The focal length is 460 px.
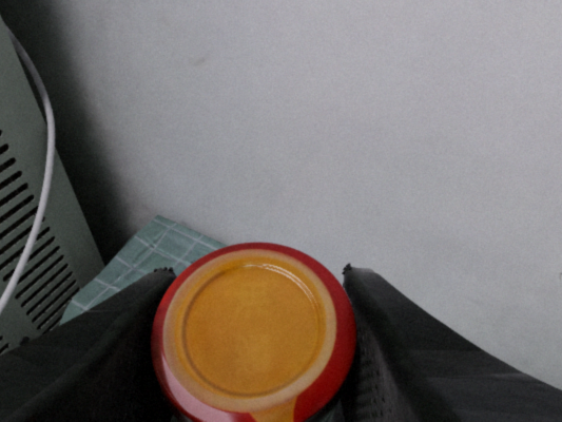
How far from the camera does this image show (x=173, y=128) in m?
0.532

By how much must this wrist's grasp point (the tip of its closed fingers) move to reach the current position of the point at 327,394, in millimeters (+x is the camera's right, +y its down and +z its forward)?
(11, 5, -29)

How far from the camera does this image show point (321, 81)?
1.299 ft

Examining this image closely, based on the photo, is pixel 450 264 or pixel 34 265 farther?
pixel 34 265

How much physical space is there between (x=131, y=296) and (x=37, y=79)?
19.25 inches

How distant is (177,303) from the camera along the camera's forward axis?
0.072 meters

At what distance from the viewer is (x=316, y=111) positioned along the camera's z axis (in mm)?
418

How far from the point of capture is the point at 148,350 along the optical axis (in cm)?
7.2

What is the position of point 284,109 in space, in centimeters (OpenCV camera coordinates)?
(0.3, -9.7, 43.5)

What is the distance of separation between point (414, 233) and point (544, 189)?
127 mm

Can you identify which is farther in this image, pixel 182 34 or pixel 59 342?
pixel 182 34

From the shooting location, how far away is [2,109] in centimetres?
43.4

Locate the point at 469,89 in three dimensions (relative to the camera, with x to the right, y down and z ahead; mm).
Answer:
(140, -90, 337)

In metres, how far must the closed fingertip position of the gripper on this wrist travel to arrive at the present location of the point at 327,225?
0.418

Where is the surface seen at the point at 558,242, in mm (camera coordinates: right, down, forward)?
(232, 26, 380)

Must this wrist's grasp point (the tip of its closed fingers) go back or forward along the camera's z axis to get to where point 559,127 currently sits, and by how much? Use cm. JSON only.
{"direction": "forward", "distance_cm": 23.0}

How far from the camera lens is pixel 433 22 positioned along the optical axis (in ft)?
1.052

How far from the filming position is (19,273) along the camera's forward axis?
43.6 cm

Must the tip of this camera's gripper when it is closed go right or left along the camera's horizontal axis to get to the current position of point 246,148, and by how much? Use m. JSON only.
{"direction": "left", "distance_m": 0.033}

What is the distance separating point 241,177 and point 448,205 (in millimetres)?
231

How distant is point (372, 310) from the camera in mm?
66

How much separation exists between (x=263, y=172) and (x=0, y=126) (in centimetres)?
26.0

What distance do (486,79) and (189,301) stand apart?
32.1cm

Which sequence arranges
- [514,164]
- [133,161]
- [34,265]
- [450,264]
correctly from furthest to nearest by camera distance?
1. [133,161]
2. [34,265]
3. [450,264]
4. [514,164]

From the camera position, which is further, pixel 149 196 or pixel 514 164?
pixel 149 196

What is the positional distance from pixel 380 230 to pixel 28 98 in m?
0.377

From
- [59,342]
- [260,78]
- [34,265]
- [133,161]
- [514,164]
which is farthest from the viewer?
[133,161]
